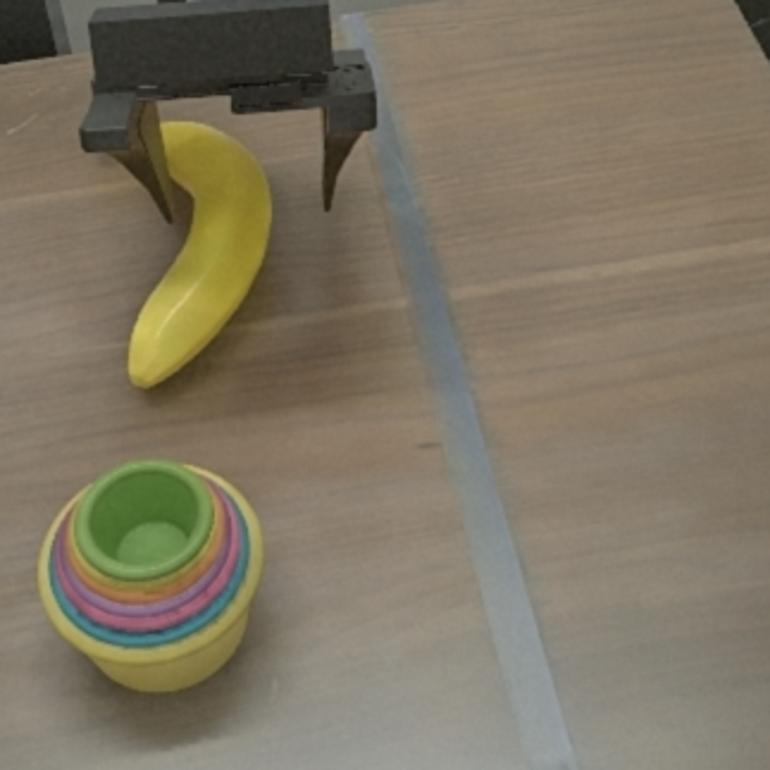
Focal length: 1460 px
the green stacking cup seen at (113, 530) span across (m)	0.051
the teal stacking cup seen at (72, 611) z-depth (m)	0.537
